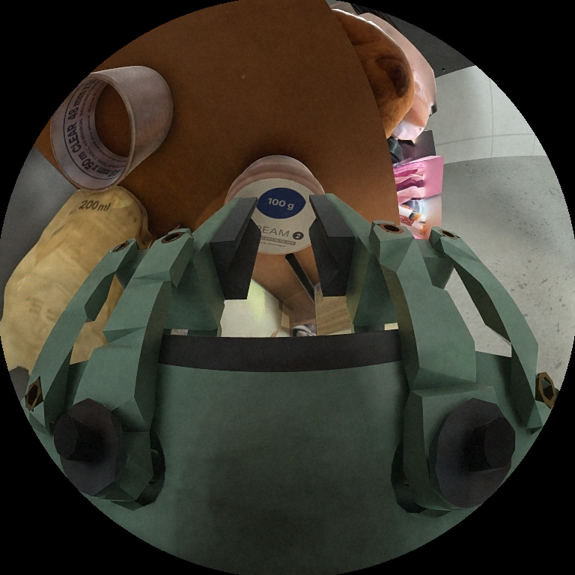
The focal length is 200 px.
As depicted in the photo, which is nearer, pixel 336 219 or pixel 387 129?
pixel 336 219

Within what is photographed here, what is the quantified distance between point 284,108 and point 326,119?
3.1 centimetres

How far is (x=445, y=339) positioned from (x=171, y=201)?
0.21 metres

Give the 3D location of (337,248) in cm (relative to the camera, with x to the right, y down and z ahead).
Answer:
(1.4, -1.1, 5.3)

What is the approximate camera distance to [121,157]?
4.13 inches

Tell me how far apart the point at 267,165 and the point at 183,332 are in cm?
14.6

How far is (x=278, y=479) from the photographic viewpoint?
0.48 inches

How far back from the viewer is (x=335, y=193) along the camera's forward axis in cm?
16.0

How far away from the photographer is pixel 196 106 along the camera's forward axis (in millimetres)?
89

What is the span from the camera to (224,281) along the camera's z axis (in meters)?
0.06

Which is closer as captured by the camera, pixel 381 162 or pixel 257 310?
pixel 381 162

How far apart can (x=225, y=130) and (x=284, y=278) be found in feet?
0.64

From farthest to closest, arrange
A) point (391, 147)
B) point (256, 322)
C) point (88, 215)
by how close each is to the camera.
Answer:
point (391, 147) > point (256, 322) > point (88, 215)

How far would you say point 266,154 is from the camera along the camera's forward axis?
129 millimetres

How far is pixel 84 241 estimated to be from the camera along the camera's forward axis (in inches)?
3.91

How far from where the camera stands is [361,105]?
0.299 ft

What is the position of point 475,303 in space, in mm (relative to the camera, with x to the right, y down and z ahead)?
(35, 3, 26)
